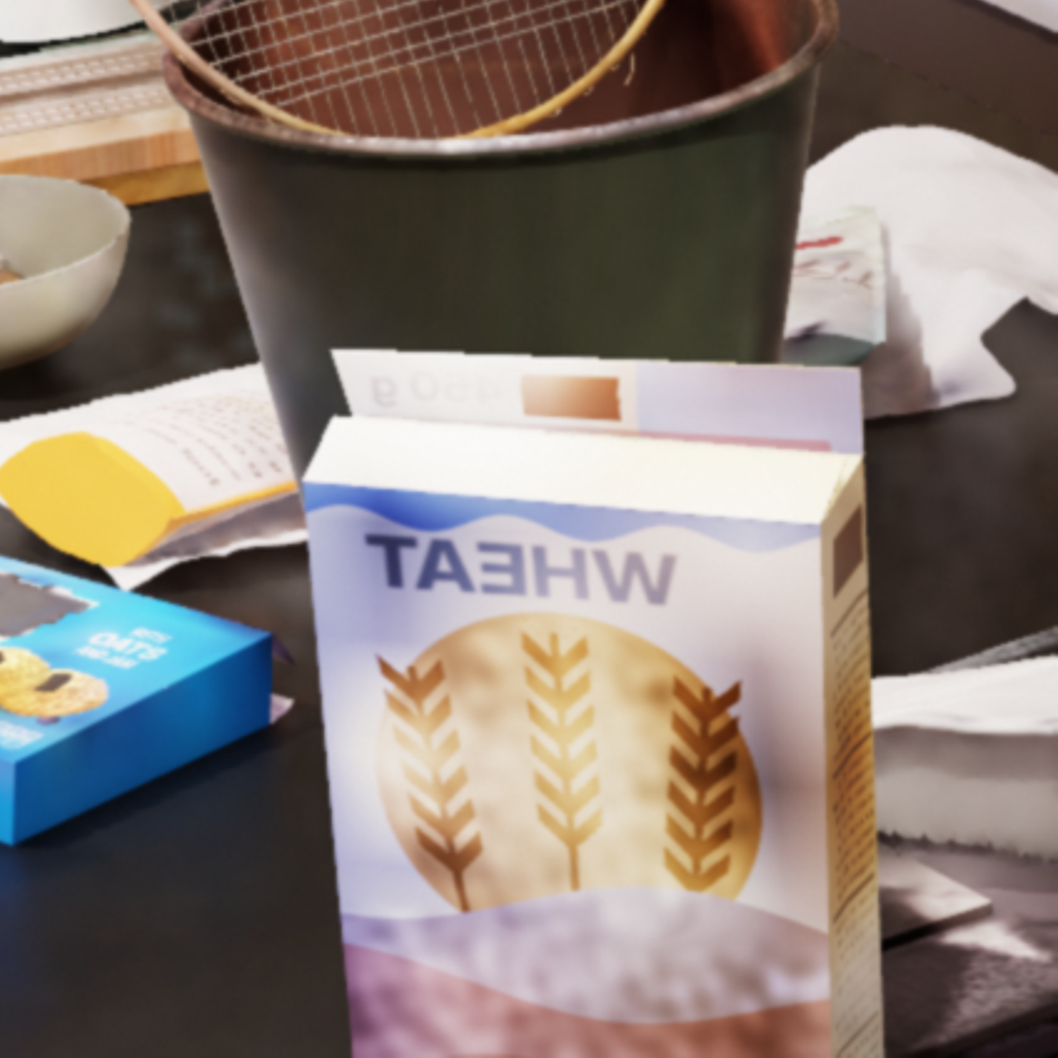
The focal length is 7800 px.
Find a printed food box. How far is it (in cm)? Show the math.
Position in the image: (672, 712)
Opposite edges: (322, 713), (870, 694)
Size in pixels = √((870 − 322)² + (713 − 694)²) = 548 px
Real size ≈ 19.4 cm
Depth = focal length × real size ÷ size in pixels = 7800 × 19.4 ÷ 548 = 276.1 cm
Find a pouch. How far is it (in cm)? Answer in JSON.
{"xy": [126, 475], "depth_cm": 339.0}
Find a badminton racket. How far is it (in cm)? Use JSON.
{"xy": [190, 61], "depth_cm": 319.6}
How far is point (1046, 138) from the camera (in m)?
3.847
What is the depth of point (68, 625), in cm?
326.1
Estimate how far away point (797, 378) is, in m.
2.689
